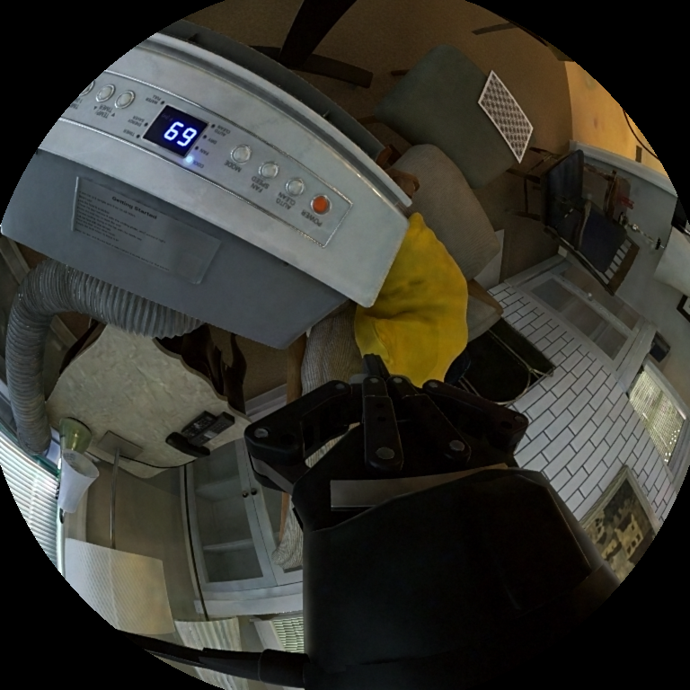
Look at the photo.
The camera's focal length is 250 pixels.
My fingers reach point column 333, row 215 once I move 24mm left, 110mm up and 60mm forward.
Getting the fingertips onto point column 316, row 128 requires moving 39mm left, 193mm up and 59mm forward.
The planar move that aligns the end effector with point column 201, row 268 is 145mm left and 72mm up.
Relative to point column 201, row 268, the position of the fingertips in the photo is lower.
